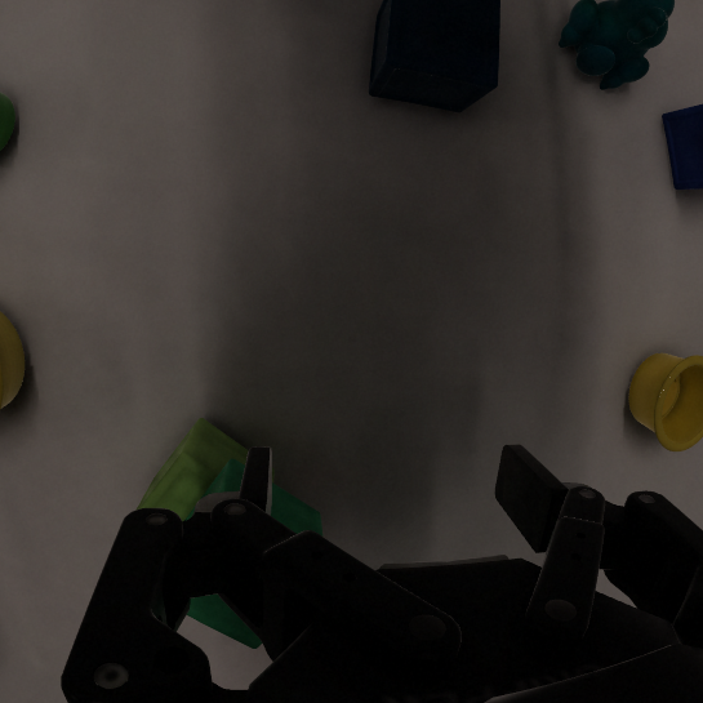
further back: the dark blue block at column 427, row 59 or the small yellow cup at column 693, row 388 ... the small yellow cup
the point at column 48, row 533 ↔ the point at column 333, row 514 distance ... 7.8 inches
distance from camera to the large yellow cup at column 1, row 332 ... 9.0 inches
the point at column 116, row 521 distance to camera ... 11.1 inches
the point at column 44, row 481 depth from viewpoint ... 10.6 inches
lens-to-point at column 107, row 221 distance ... 9.6 inches
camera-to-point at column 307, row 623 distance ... 3.8 inches
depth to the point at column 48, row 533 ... 10.9 inches
